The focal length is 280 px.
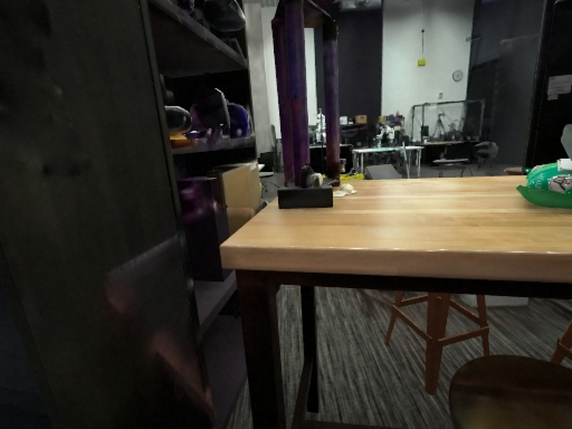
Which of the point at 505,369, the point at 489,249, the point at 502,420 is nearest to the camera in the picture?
the point at 489,249

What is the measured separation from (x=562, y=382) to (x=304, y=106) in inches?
29.09

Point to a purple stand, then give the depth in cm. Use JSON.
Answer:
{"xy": [294, 11], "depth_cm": 57.6}

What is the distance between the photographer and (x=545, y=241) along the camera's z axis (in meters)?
0.34

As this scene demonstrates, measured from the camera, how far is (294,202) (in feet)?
1.92

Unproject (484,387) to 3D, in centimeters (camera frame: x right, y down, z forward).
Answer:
(37.1, 32.3, 52.1)

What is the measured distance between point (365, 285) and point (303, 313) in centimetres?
67.3

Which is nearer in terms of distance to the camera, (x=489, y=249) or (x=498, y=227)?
(x=489, y=249)

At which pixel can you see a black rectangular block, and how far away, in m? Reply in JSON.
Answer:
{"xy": [297, 194], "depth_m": 0.580}

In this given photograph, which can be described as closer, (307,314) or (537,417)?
(537,417)

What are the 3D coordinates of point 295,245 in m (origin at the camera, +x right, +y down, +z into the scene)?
(0.013, 0.043, 0.386)

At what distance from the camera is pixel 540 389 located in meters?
0.51

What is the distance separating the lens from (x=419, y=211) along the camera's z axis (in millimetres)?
511

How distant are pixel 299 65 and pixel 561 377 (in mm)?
807

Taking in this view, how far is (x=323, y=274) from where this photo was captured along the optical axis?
1.383 ft

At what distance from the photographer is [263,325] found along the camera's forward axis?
0.44 meters

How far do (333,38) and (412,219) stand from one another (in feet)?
1.78

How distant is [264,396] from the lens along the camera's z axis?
478mm

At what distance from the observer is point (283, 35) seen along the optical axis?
690mm
